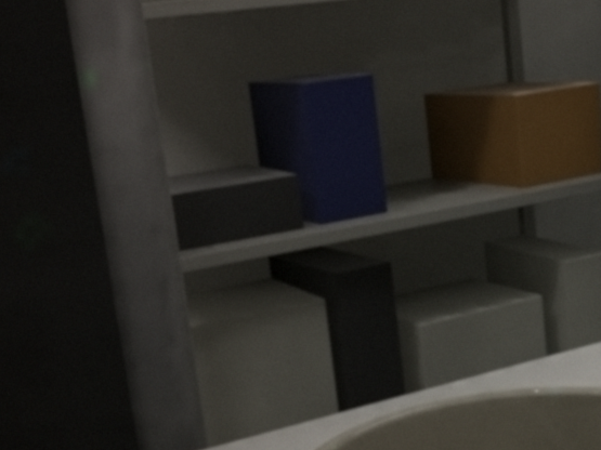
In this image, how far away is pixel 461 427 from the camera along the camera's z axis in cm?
22.5

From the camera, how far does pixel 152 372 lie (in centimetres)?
66.1

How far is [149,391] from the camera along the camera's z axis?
2.173ft

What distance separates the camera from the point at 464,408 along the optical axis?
0.733 ft

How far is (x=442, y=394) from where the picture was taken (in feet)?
1.652

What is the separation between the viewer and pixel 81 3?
0.630 metres

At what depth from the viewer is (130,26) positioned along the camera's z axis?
0.640m
